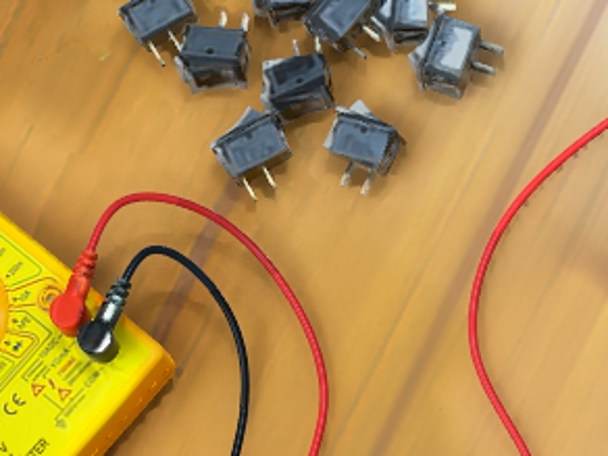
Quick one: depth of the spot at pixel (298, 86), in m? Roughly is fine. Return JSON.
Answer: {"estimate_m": 1.7}
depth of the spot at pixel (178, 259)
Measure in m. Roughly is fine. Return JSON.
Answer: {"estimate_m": 1.7}
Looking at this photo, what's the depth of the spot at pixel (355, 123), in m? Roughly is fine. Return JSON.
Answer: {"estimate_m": 1.7}
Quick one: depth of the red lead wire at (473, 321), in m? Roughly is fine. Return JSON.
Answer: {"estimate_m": 1.7}
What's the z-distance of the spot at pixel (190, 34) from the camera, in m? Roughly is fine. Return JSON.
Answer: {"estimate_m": 1.7}
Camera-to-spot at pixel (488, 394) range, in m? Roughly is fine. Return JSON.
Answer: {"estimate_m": 1.7}
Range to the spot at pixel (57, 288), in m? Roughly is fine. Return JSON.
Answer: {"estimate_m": 1.7}
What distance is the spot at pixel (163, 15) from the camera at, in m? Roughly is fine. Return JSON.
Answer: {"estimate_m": 1.7}
